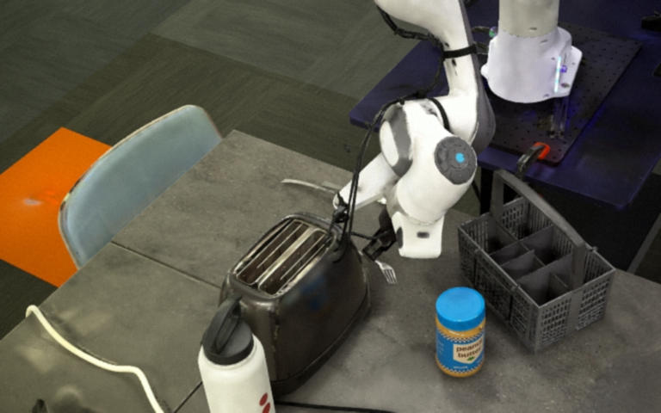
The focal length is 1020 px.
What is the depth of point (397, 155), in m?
1.522
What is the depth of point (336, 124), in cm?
366.2
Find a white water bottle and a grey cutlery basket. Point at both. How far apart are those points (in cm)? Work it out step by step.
White water bottle: at (231, 383), depth ≈ 135.8 cm
Grey cutlery basket: at (517, 268), depth ≈ 162.1 cm
Difference across the image ≈ 45.3 cm
Depth difference = 162.1 - 135.8 = 26.3 cm
Total distance = sqrt(difference across the image^2 + depth difference^2) = sqrt(45.3^2 + 26.3^2) = 52.4 cm
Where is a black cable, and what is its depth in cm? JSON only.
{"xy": [323, 407], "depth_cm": 154.3}
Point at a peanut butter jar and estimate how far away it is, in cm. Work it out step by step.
Position in the image: (453, 356)
Opposite edges: (436, 345), (484, 346)
Span in pixels = sqrt((484 - 436)^2 + (346 - 345)^2) = 48 px
Actual span ≈ 7.3 cm
Depth = focal length * actual span / span in pixels = 1020 * 7.3 / 48 = 155.1 cm
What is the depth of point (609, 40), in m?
2.195
